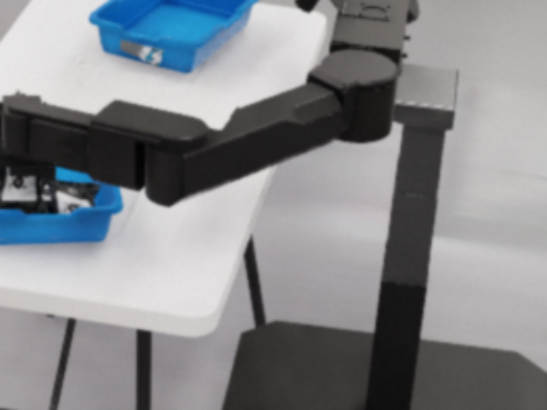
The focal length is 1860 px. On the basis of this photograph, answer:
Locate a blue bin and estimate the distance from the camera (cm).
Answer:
[140,25], 367.0 cm

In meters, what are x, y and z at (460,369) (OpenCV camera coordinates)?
(0.363, 0.319, 3.595)

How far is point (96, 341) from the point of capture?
4017mm

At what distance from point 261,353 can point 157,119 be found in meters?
1.042

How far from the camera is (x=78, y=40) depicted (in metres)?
3.593

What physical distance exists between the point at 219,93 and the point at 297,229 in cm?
110.6

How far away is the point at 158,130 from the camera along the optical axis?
2611 mm

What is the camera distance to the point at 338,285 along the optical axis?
4.292 meters

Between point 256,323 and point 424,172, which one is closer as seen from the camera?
point 424,172

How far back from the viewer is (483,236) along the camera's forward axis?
4.542 m

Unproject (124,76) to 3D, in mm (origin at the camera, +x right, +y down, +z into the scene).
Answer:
(-278, -240, 3470)

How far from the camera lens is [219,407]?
384.0 cm

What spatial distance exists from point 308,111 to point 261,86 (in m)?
0.725

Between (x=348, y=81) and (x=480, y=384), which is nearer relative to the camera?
(x=348, y=81)

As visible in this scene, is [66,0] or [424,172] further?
[66,0]

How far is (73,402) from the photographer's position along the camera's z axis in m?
3.816

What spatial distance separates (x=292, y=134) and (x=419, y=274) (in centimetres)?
54.1

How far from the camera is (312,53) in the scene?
11.882ft
